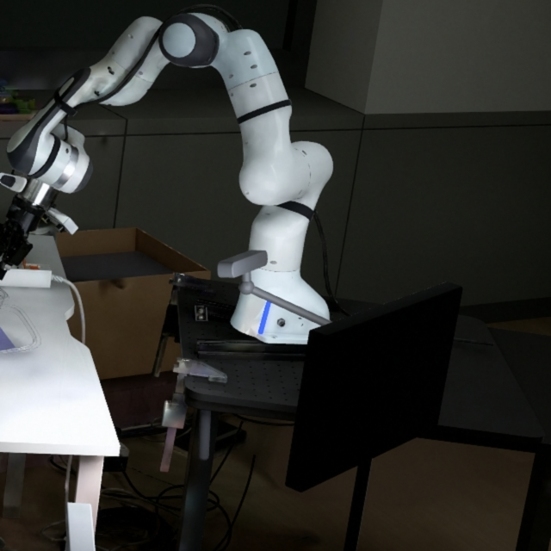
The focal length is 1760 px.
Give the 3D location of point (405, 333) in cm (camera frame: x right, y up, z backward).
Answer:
(21.3, -9.5, -288.2)

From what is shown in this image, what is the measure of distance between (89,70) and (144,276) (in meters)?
1.30

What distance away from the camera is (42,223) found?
16.009ft

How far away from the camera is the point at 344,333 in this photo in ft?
8.91

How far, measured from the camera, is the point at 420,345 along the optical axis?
9.640 feet

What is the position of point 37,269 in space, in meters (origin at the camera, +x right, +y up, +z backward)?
(-0.526, 0.014, -3.893)

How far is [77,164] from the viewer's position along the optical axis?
364.6cm

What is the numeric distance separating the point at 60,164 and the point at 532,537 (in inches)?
51.39

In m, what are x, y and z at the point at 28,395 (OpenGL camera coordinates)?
(-0.464, -0.226, -3.317)

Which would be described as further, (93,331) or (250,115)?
(93,331)

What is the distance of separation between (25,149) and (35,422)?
655 millimetres

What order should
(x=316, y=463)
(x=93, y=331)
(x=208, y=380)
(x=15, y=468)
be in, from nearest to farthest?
(x=316, y=463), (x=208, y=380), (x=15, y=468), (x=93, y=331)

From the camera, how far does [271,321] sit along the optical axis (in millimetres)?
3582

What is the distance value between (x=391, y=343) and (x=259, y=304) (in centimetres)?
75.9

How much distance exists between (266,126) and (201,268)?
59.86 inches

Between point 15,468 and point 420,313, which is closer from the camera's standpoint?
point 420,313

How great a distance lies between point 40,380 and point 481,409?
0.88m

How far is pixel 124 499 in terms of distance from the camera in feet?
14.93

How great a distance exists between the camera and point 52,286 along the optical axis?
391.8cm

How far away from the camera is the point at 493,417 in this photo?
3.50 metres

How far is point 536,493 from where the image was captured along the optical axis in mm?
3837

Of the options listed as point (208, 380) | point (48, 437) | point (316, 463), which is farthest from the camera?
point (208, 380)

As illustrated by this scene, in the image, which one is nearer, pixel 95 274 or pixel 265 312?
pixel 265 312
